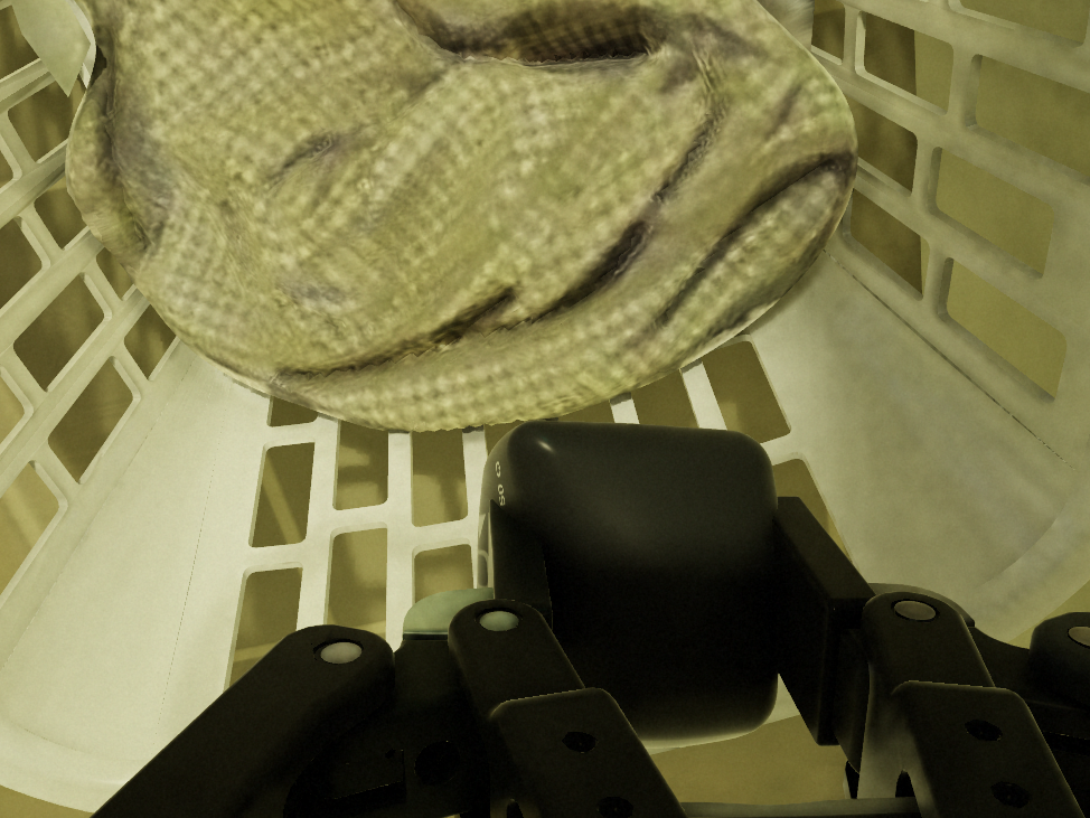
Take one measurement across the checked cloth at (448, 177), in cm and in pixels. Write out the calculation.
True size ~ 30.1 cm
Edges: (66, 177), (856, 177)
Size in the image = 856 - 66 = 790 px
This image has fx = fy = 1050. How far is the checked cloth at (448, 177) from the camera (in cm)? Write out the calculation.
Distance = focal length * true size / size in the image = 1050 * 30.1 / 790 = 40.0 cm
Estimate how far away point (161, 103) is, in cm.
40.4
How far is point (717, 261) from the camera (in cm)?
40.3
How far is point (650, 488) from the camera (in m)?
0.150
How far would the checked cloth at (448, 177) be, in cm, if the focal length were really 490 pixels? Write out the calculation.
Distance = focal length * true size / size in the image = 490 * 30.1 / 790 = 18.7 cm
